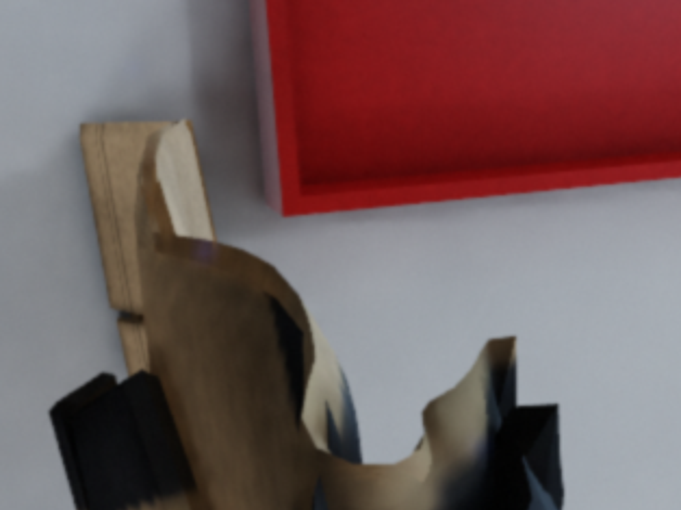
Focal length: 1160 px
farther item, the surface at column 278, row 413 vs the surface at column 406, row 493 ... surface at column 278, row 413
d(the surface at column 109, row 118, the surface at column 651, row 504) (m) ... 0.346
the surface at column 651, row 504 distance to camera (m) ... 0.615
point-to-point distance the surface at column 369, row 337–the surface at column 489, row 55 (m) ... 0.145
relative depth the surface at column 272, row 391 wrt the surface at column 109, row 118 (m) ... -0.409
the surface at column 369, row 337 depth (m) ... 0.559
